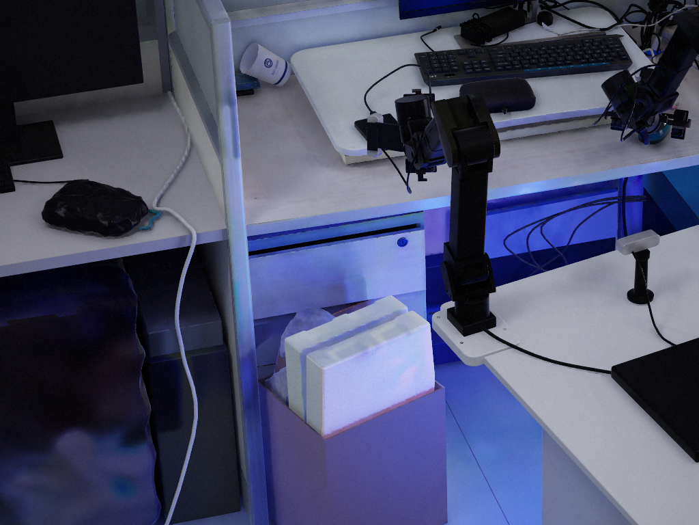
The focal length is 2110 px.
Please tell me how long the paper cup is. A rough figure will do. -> approx. 0.1 m
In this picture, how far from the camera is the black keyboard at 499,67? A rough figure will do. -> approx. 4.4 m
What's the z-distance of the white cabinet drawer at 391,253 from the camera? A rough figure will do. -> approx. 4.3 m
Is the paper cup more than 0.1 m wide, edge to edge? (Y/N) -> N
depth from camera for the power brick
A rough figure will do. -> approx. 4.5 m
